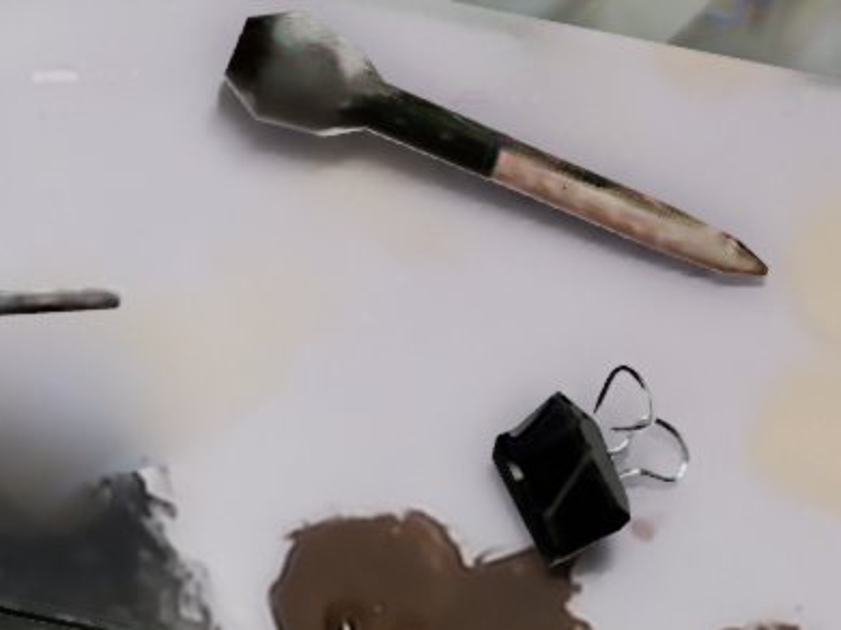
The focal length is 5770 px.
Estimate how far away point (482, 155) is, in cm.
107.3
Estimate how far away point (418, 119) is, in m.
1.072
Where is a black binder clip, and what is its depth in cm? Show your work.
Location: (568, 444)
Edge pixels: (554, 393), (627, 524)
Span in pixels = √((627 − 554)² + (524 − 393)²) = 150 px
Real span ≈ 2.8 cm
Distance = focal length × real span ÷ span in pixels = 5770 × 2.8 ÷ 150 = 107.7 cm
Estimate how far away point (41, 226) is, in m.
1.071
